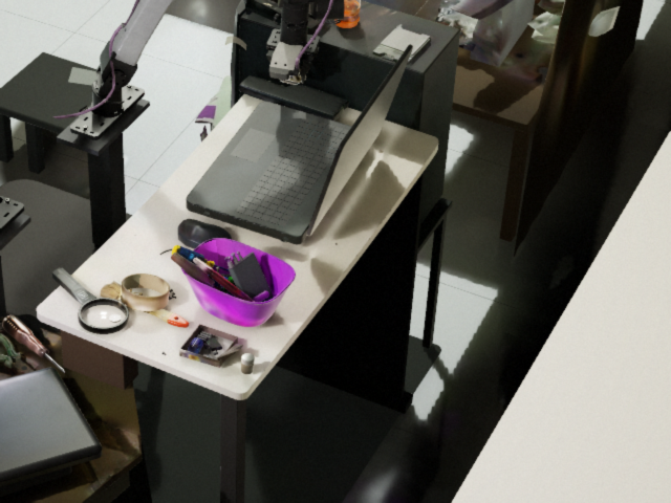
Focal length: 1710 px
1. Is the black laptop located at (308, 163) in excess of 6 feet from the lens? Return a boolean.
true
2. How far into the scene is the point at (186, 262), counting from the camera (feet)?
10.3 feet
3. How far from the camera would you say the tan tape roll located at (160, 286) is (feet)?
10.6 feet
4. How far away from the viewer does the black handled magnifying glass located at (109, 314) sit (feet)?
10.3 feet
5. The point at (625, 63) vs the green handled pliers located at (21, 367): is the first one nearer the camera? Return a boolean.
false
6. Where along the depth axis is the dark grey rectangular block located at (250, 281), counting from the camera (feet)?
10.4 feet
